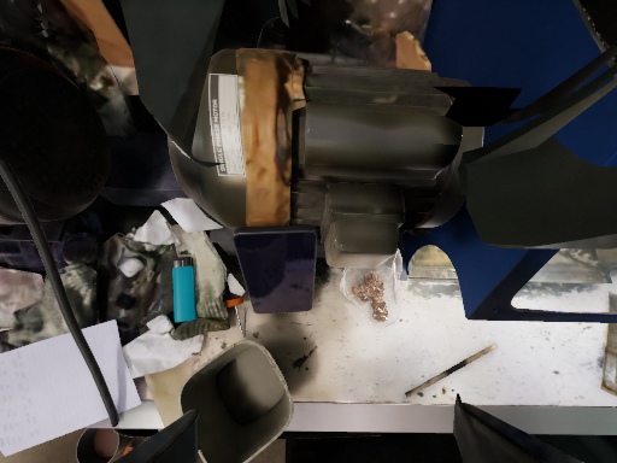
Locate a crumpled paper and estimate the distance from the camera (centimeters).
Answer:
[150, 236], 35.4 centimeters

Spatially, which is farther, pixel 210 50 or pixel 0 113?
pixel 0 113

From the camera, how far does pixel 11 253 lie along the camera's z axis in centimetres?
34.5

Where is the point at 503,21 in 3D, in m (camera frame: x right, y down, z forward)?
(0.164, -0.177, 0.220)

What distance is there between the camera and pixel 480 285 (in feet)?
0.773

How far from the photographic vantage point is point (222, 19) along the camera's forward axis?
0.537 meters

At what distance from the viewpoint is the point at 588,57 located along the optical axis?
152 mm

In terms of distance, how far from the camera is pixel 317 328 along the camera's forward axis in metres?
0.364

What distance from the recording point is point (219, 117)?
0.192 m

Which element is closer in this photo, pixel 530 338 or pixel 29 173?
pixel 29 173

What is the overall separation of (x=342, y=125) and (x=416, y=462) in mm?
819

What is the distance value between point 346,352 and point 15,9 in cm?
54.6

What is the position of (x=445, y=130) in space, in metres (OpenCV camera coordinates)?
(0.095, -0.070, 0.181)

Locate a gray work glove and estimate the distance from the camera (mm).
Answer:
(206, 297), 340 mm

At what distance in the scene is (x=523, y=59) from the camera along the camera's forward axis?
0.649 ft

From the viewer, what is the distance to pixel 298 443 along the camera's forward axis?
639 mm

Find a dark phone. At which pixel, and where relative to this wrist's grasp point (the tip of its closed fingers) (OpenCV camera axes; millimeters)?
(282, 264), offset (-35, -28, 194)

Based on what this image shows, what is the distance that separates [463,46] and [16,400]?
0.644 meters

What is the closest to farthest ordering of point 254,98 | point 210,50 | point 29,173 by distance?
point 210,50
point 254,98
point 29,173

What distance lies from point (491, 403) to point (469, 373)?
0.041 meters
